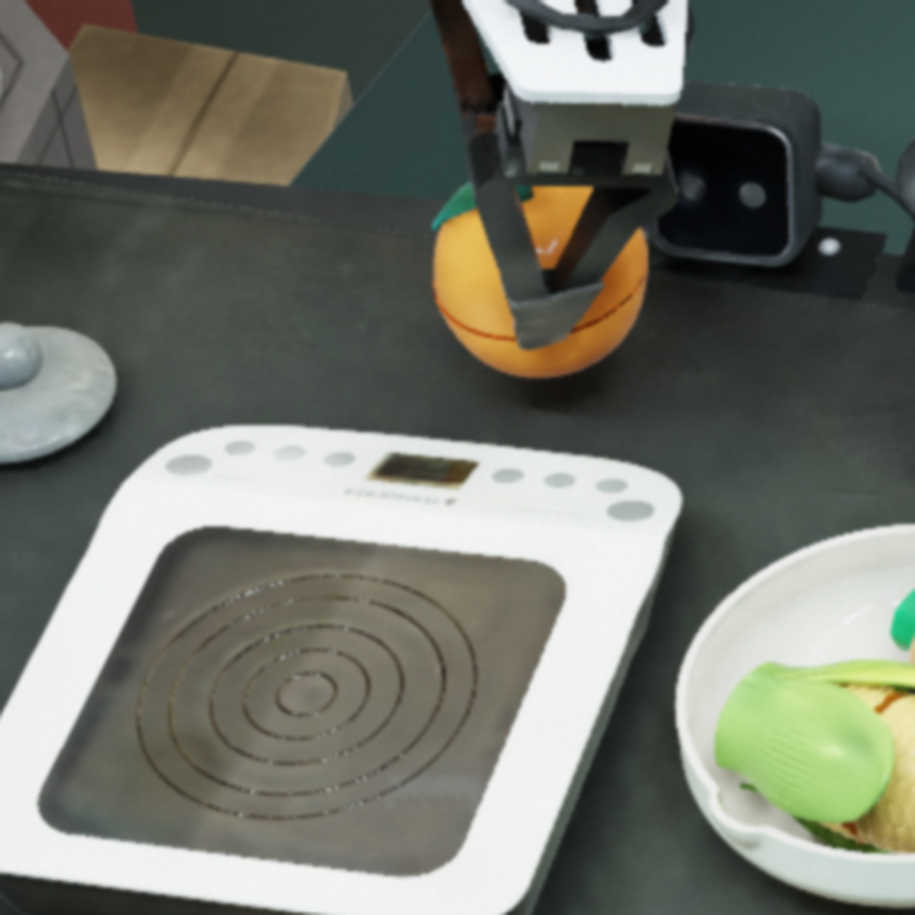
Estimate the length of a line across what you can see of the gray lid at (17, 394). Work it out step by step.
Real size ≈ 4.0 cm
Endpoints: (17, 324), (17, 462)
Apparent size = 462 − 324 = 138 px
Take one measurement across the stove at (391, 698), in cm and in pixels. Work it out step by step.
Real size ≈ 15.7 cm
Endpoints: (34, 650), (606, 728)
Apparent size = √((606 − 34)² + (728 − 650)²) = 577 px
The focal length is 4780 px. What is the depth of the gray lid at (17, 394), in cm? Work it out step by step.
Depth = focal length × real size / apparent size = 4780 × 4.0 / 138 = 138.6 cm
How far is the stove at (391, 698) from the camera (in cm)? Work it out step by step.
Depth = focal length × real size / apparent size = 4780 × 15.7 / 577 = 130.1 cm
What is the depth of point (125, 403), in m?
1.373
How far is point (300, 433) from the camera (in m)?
1.318
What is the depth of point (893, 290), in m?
1.364
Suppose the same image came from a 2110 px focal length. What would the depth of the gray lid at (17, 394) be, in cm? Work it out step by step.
Depth = focal length × real size / apparent size = 2110 × 4.0 / 138 = 61.2 cm
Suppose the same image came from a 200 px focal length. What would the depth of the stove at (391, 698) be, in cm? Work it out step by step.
Depth = focal length × real size / apparent size = 200 × 15.7 / 577 = 5.4 cm
